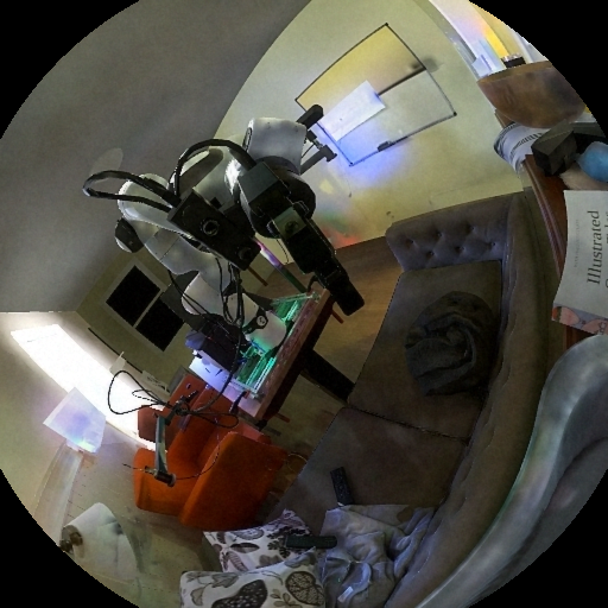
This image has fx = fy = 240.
Need the farther of the light grey blanket near [378, 533] and the black remote near [340, 483] from the camera. Checking the light grey blanket near [378, 533] against the black remote near [340, 483], the farther from the camera turns out to be the black remote.
Compare the depth of the sofa seat near [388, 454] and the point at [245, 431]; which is closer to the camera? In this photo, of the sofa seat near [388, 454] and the point at [245, 431], the one closer to the camera is the sofa seat near [388, 454].
The dark grey blanket near [462, 336] — depth? In camera coordinates, the dark grey blanket near [462, 336] has a depth of 0.613 m.
When you look at this photo, can you tell me which of the two, the point at [247, 550] or the point at [188, 443], is positioned farther away from the camera that took it? Of the two, the point at [247, 550] and the point at [188, 443], the farther is the point at [188, 443].
Do you think the point at [120, 122] or the point at [416, 354] is closer to the camera? The nearer to the camera, of the point at [120, 122] and the point at [416, 354], is the point at [416, 354].
